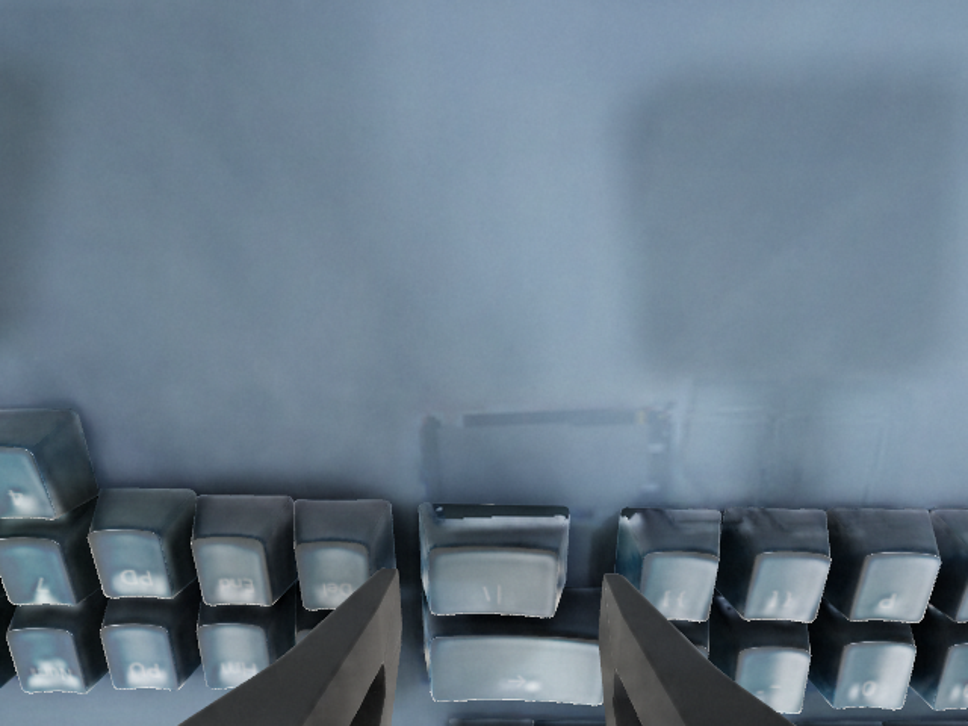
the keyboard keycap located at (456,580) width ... 27 mm
